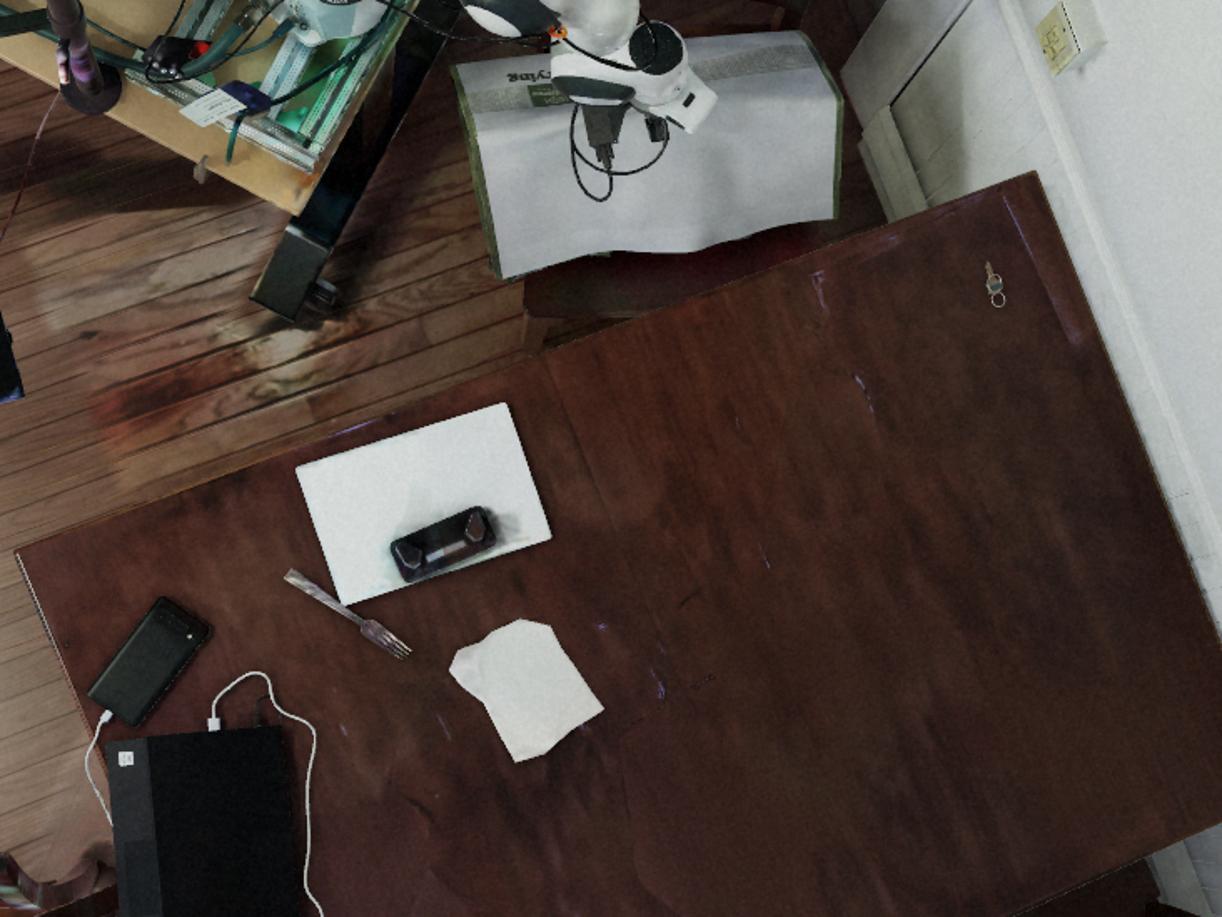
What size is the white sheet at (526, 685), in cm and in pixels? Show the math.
Physical span ≈ 17.5 cm
Edge pixels: (489, 633), (563, 736)
Span in pixels = √((563 − 489)² + (736 − 633)²) = 127 px
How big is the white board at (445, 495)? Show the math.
Physical span ≈ 29.9 cm
Edge pixels: (319, 537), (528, 468)
Span in pixels = √((528 − 319)² + (537 − 468)²) = 220 px
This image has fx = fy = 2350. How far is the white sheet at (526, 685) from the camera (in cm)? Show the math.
Distance from the camera = focal length × physical span / span in pixels = 2350 × 17.5 / 127 = 323.8 cm
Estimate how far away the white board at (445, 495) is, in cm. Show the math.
Distance from the camera = focal length × physical span / span in pixels = 2350 × 29.9 / 220 = 319.4 cm
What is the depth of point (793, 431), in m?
3.357
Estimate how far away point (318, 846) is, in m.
3.180
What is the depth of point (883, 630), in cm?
336.3
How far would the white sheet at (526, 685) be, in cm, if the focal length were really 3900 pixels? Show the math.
Distance from the camera = focal length × physical span / span in pixels = 3900 × 17.5 / 127 = 537.4 cm
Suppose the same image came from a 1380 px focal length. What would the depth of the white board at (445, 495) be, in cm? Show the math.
Distance from the camera = focal length × physical span / span in pixels = 1380 × 29.9 / 220 = 187.6 cm
